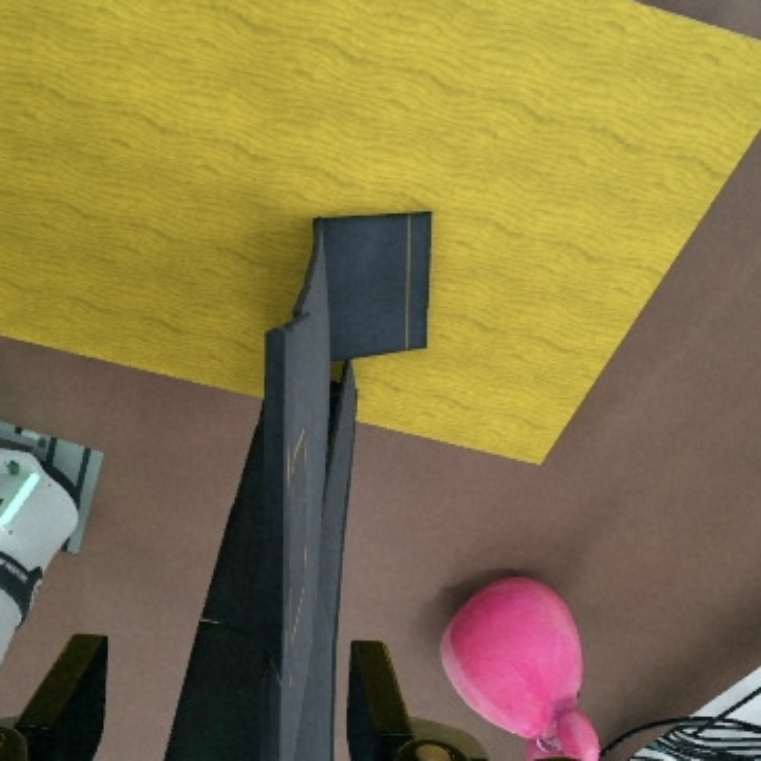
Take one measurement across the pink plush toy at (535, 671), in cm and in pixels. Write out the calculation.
Actual span ≈ 15.0 cm
Opposite edges: (454, 687), (580, 663)
Apparent span = √((580 − 454)² + (687 − 663)²) = 128 px
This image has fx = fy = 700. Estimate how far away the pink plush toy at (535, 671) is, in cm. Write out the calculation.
Depth = focal length × actual span / apparent span = 700 × 15.0 / 128 = 82.0 cm
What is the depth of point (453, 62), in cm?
44.1
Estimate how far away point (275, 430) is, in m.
0.140
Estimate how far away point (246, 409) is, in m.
0.743
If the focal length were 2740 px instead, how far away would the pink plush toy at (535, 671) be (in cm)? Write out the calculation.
Depth = focal length × actual span / apparent span = 2740 × 15.0 / 128 = 321.1 cm
